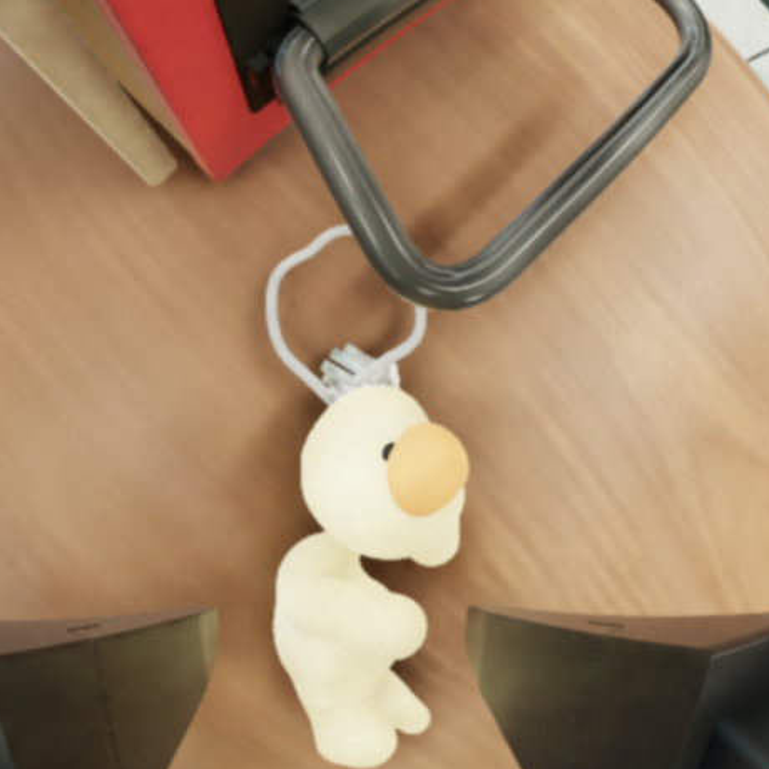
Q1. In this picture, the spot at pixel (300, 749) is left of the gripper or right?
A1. Left

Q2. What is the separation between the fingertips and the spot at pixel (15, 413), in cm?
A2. 9.9 cm

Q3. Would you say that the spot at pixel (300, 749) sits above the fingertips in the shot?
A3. No

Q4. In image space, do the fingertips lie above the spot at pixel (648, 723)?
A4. Yes

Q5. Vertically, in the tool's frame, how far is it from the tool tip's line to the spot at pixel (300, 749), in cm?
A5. Down 5.3 cm

